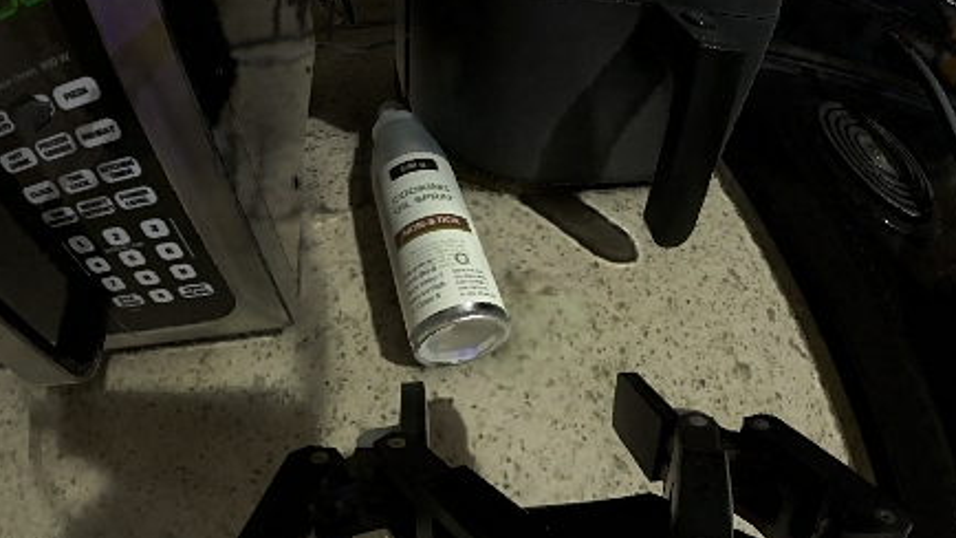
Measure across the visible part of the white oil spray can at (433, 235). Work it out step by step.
Real size ≈ 4.9 cm
Endpoints: (388, 249), (473, 224)
Size in the image = √((473 - 388)² + (249 - 224)²) = 89 px
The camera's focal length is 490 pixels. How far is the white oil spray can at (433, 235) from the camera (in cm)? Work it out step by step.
Distance from the camera = focal length · real size / size in the image = 490 · 4.9 / 89 = 27.0 cm
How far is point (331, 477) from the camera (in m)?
0.105
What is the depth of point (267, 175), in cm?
22.3
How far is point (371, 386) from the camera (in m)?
0.269
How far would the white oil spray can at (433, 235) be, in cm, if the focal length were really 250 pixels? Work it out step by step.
Distance from the camera = focal length · real size / size in the image = 250 · 4.9 / 89 = 13.8 cm
